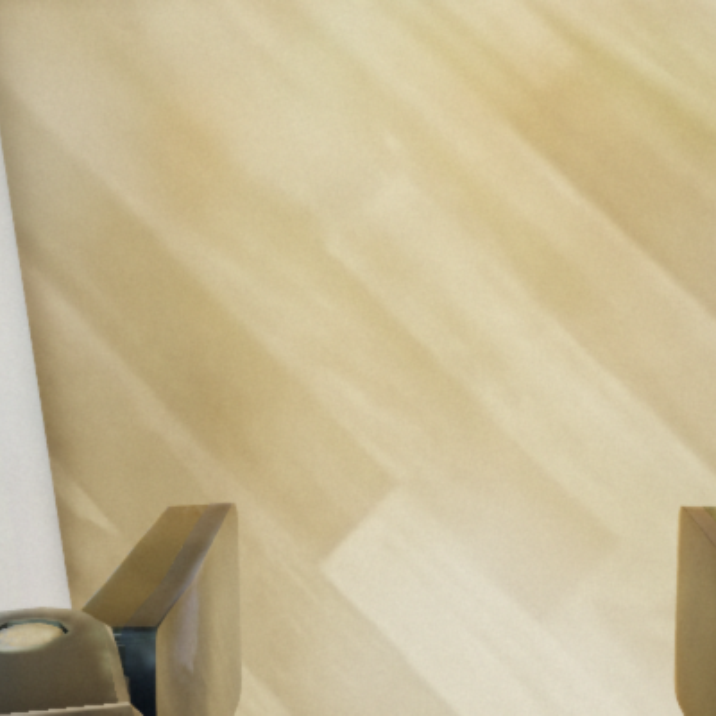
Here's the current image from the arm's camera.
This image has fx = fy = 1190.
If the gripper were to line up with the surface at (x=278, y=192), would it shift left or right? Left, that's it.
What lateral offset do the fingertips have to make up to be aligned with the surface at (x=419, y=337) in cm? 0.3 centimetres left or so.
How far must the jaws travel forward to reach the level of the surface at (x=278, y=192) in cm? It's 17.4 centimetres.
Estimate the vertical offset, in the end effector's frame, from the end-effector axis to the surface at (x=278, y=192). I need it in cm. About 4.2 centimetres up.
how far forward along the tool axis is the surface at (x=419, y=337) relative to the finger tips
I need it in cm. About 16.0 centimetres, forward only.
In the picture from the camera on the wrist, what's the up/down difference between the surface at (x=419, y=337) and the gripper's direction line in cm? 0.8 centimetres up.
